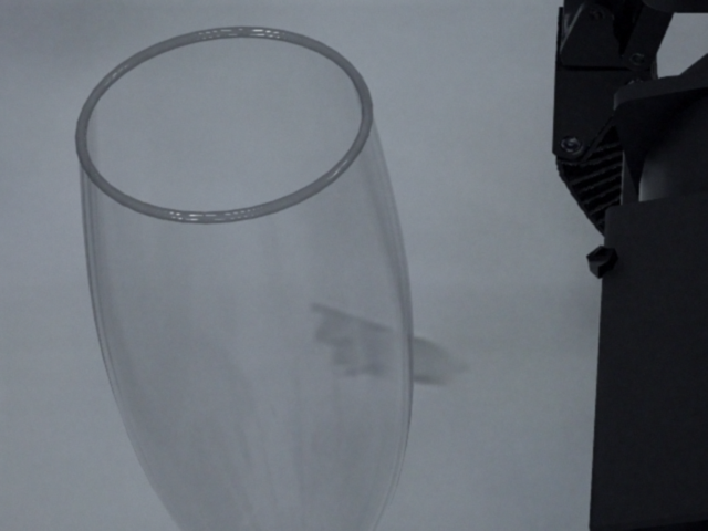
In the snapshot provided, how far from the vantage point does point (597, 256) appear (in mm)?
340

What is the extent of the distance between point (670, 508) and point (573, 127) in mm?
391

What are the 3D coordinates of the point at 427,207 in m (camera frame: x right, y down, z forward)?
(0.021, -0.017, 0.795)

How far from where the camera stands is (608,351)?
1.082 ft

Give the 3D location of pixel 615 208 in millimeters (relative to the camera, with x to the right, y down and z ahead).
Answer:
(33, -7, 348)

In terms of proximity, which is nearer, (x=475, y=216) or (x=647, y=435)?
(x=647, y=435)

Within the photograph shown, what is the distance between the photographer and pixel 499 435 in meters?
0.73

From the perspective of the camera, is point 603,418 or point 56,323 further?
point 56,323

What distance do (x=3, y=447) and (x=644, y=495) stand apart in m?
0.45

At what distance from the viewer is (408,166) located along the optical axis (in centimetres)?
80.9

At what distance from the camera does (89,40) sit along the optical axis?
34.17 inches

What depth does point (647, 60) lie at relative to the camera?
676 mm

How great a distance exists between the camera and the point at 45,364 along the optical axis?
761 millimetres

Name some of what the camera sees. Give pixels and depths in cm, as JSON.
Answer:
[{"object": "clear wine glass", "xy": [272, 423], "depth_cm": 50.7}]

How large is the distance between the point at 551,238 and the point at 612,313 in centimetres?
44.8

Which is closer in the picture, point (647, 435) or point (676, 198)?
point (647, 435)

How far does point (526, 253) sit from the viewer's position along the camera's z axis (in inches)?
30.60

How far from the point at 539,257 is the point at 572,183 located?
2.90 inches
